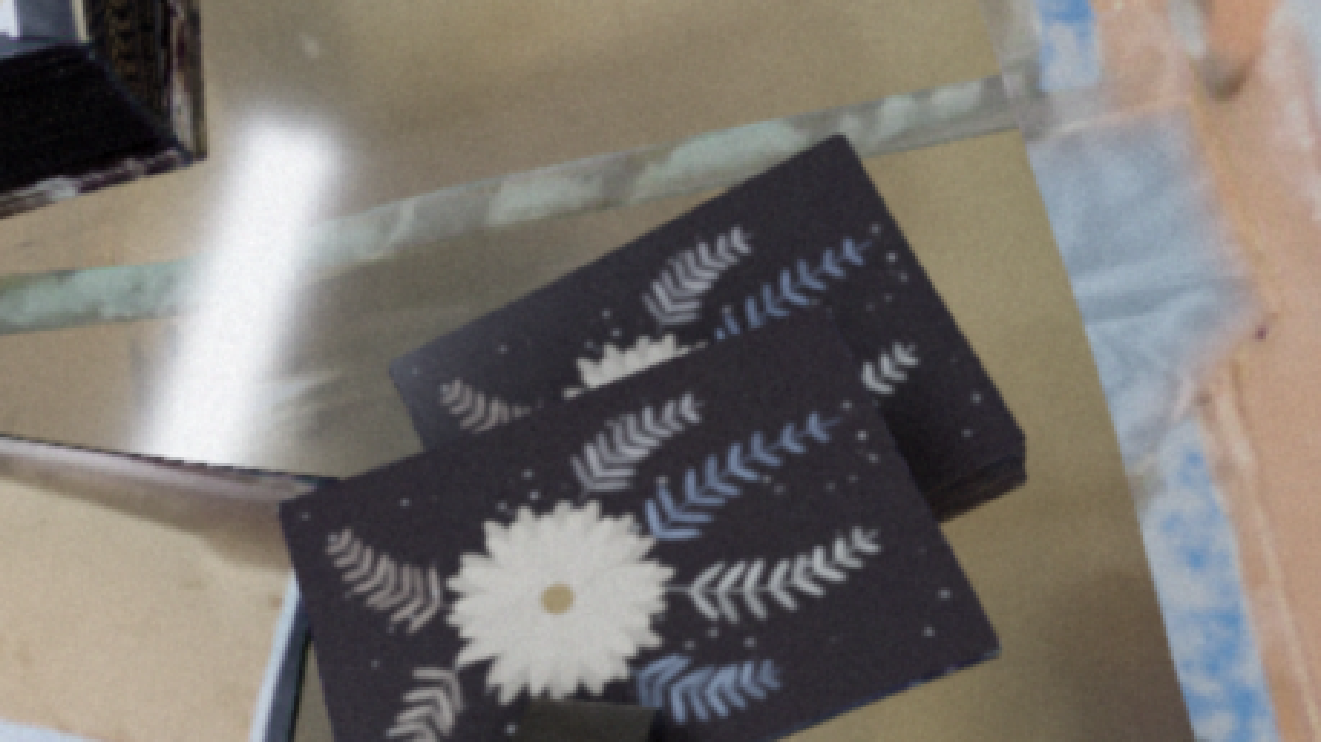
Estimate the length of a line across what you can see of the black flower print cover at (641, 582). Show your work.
Real size ≈ 17.2 cm
Edge pixels: (325, 701), (914, 480)
Apparent size = sqrt((914 - 325)^2 + (701 - 480)^2) = 629 px
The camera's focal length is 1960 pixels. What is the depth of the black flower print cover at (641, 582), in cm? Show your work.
Depth = focal length * real size / apparent size = 1960 * 17.2 / 629 = 53.6 cm
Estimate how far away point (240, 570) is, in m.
0.685
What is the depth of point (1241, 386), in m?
0.659
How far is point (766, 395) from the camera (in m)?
0.567
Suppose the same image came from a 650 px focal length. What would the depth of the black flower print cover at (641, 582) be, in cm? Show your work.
Depth = focal length * real size / apparent size = 650 * 17.2 / 629 = 17.8 cm
